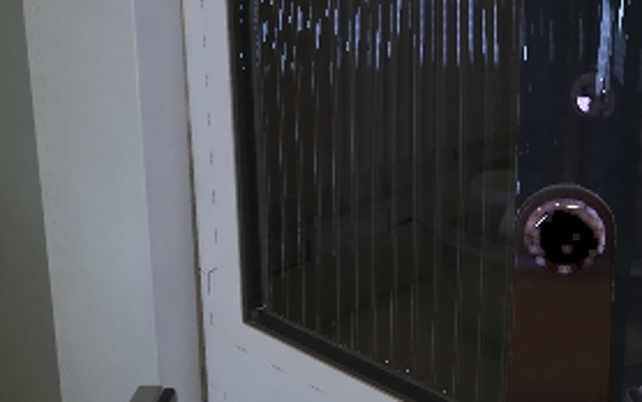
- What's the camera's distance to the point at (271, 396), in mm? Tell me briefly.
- The camera is 458 mm from the point at (271, 396).
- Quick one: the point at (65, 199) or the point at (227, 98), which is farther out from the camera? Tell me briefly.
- It's the point at (65, 199).
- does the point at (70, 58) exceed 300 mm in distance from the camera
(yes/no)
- yes
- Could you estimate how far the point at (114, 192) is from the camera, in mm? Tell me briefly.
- The camera is 800 mm from the point at (114, 192).
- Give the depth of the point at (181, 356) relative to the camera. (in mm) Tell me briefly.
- Somewhere near 833 mm.
